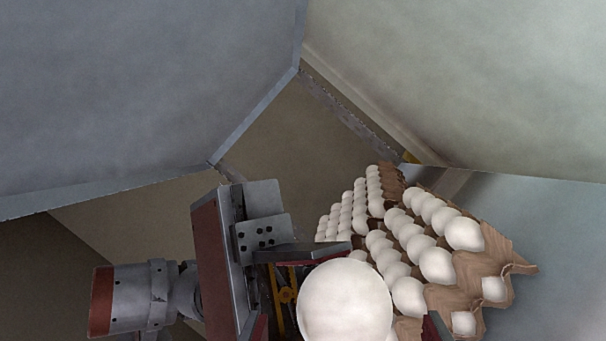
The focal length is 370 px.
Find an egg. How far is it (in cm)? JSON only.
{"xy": [335, 297], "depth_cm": 13.8}
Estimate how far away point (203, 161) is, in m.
1.060
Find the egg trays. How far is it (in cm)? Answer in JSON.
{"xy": [472, 322], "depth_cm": 39.4}
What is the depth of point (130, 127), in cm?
44.2
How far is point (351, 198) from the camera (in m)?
0.945
